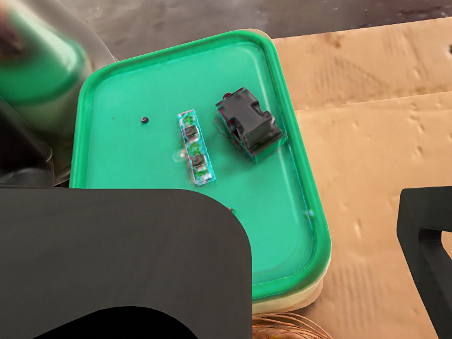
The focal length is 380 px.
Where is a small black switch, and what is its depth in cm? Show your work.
Pixel: (235, 108)
Endpoints: (233, 138), (262, 111)
Size in pixels = √((262 - 233)² + (138 - 111)²) = 40 px
Actual size ≈ 2.5 cm
Distance from the camera = focal length · actual size / size in pixels = 380 · 2.5 / 40 = 23.8 cm
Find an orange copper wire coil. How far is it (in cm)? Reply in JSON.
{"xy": [269, 333], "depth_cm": 22.3}
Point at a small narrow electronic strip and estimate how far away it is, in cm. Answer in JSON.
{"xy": [198, 168], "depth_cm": 22.5}
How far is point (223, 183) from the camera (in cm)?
22.2
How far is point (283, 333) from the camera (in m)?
0.222
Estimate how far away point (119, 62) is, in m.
0.286
